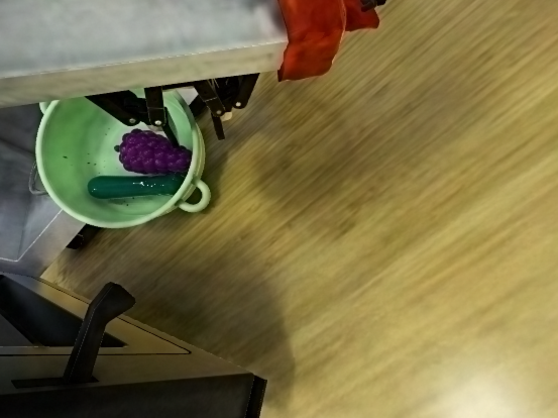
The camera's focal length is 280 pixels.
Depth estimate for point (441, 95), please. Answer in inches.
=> 8
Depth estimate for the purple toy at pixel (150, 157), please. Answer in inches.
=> 11
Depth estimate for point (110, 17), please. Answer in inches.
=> 4
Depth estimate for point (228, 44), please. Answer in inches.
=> 4
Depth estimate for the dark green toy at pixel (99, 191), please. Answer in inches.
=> 12
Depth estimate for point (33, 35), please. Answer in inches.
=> 4
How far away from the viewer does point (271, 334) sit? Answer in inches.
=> 8
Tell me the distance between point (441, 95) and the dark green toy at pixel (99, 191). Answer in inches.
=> 13
